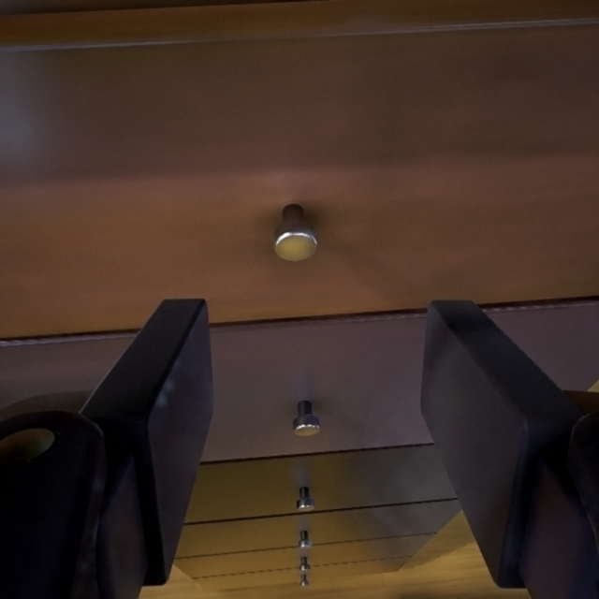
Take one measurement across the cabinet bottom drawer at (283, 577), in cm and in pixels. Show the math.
Actual size ~ 35.1 cm
Edges: (202, 586), (402, 566)
Apparent size = sqrt((402 - 202)**2 + (586 - 566)**2) = 201 px
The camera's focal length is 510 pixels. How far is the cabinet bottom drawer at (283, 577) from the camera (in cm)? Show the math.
Depth = focal length * actual size / apparent size = 510 * 35.1 / 201 = 89.1 cm
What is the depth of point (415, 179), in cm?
16.2
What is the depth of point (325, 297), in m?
0.209
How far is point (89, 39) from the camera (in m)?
0.120
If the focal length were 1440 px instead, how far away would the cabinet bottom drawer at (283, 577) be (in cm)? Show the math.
Depth = focal length * actual size / apparent size = 1440 * 35.1 / 201 = 251.5 cm
